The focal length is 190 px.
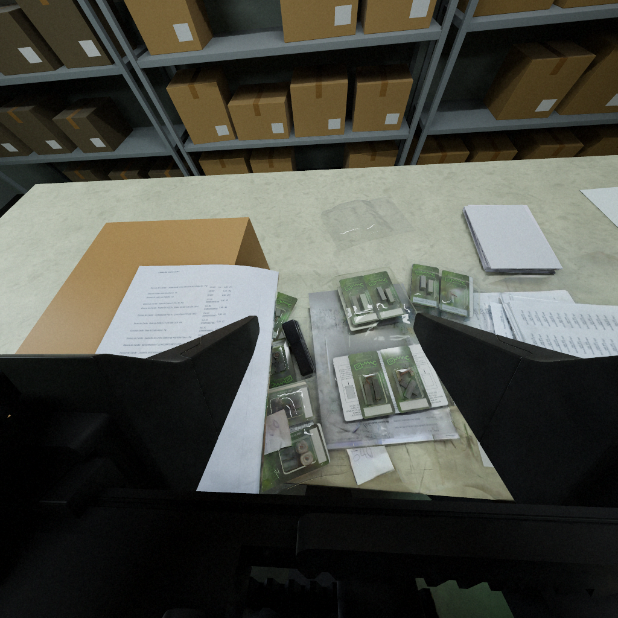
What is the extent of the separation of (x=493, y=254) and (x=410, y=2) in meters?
1.635

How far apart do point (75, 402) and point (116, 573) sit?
0.104 ft

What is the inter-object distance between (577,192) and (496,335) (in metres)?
0.872

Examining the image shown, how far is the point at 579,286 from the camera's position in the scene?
410 mm

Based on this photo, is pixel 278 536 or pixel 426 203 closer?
pixel 278 536

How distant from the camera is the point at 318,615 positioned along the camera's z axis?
3.3 cm

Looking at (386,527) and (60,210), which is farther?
(60,210)

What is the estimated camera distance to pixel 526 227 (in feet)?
1.522

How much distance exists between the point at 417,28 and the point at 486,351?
2000 mm

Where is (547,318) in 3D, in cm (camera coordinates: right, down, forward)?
(45.3, 1.9, 37.0)

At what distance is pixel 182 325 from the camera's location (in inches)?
9.77

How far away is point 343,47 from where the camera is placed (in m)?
1.139

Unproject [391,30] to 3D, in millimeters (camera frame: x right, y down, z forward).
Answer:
(473, -1599, 1120)

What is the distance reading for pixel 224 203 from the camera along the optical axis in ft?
2.007

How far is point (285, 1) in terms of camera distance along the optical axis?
3.441ft

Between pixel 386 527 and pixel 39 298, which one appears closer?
pixel 386 527

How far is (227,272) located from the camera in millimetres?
285
